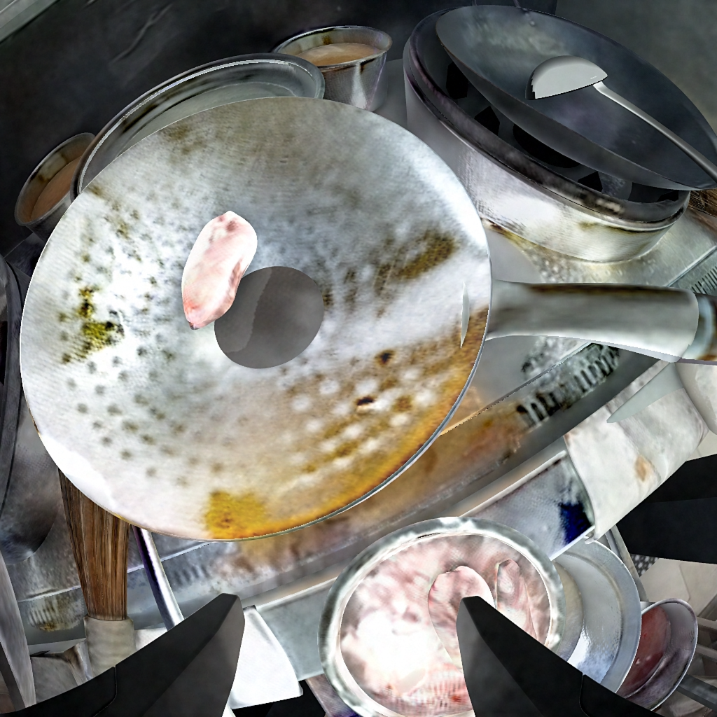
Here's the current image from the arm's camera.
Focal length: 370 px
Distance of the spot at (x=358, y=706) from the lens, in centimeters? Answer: ~16.7cm
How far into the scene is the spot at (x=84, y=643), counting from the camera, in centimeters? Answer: ~22.0cm
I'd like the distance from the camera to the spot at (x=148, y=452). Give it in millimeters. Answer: ~146mm
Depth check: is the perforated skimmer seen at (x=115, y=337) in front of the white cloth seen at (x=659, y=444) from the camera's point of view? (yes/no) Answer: Yes
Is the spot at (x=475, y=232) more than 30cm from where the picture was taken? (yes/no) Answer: No
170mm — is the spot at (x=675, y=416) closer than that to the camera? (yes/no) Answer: No
